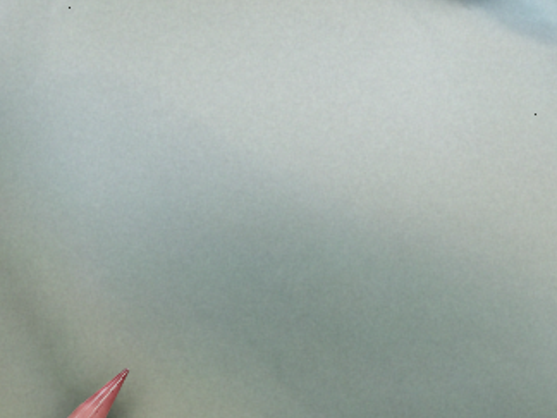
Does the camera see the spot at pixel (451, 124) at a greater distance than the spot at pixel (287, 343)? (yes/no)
yes

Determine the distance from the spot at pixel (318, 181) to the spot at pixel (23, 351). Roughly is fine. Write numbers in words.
ten centimetres

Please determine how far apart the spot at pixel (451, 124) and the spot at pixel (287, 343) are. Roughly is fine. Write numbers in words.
ten centimetres

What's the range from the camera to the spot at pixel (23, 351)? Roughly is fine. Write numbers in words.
twenty-four centimetres

